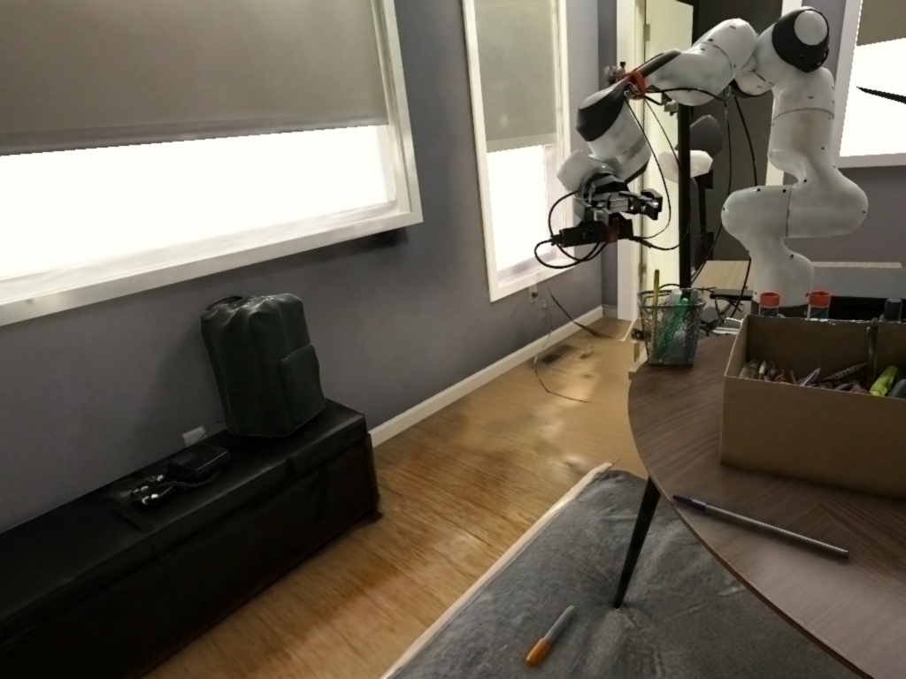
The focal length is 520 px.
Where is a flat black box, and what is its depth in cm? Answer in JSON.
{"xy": [205, 464], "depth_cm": 164.0}
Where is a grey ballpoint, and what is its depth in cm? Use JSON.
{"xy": [810, 541], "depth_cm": 46.4}
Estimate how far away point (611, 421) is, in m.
2.509
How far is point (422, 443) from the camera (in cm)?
251.9
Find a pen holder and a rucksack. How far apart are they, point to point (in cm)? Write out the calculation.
Pen holder: pixel (668, 361), depth ≈ 87.2 cm
Rucksack: pixel (253, 339), depth ≈ 171.9 cm
Gap across the image ≈ 102.4 cm
Depth gap = 171.9 - 87.2 = 84.7 cm
Distance = √(gap across the image² + depth gap²) = √(102.4² + 84.7²) = 132.9 cm
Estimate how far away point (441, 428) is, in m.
2.632
